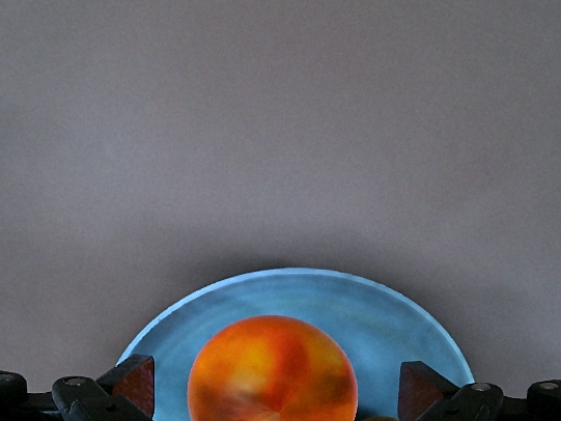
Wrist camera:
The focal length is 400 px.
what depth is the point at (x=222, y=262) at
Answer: 20.5 centimetres
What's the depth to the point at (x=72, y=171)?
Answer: 20.8 centimetres
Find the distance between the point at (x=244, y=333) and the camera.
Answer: 14.4 centimetres
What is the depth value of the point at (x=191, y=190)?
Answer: 20.9 centimetres
